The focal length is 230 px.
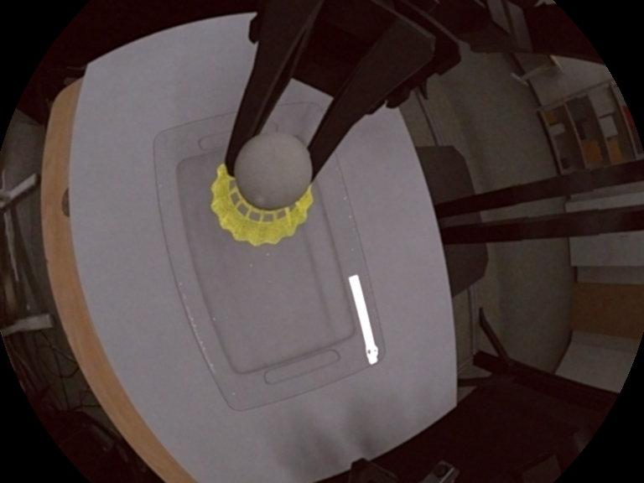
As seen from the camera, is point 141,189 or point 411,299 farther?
point 411,299

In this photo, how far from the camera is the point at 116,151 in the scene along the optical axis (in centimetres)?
18.9

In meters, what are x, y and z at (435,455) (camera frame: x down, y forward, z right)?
(1.175, 0.758, 0.623)

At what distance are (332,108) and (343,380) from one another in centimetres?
29.3

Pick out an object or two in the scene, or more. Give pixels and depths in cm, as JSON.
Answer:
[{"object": "yellow shuttlecock", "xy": [288, 174], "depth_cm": 6.0}]

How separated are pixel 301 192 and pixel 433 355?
0.36 metres

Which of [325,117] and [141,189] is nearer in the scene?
[325,117]

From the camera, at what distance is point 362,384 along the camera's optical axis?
10.53 inches

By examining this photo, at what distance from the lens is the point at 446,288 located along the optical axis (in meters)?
0.31

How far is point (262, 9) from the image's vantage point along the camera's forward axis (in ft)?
0.25

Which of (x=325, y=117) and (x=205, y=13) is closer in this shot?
(x=325, y=117)

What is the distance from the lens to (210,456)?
0.20m

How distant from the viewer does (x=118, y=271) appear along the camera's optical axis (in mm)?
190

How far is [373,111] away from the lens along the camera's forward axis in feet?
0.38

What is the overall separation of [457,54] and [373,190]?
0.709 feet

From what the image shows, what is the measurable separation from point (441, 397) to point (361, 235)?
13.35 inches

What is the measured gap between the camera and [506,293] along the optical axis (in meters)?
1.29

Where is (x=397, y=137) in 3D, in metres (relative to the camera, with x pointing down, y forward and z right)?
(-0.149, 0.298, 0.108)
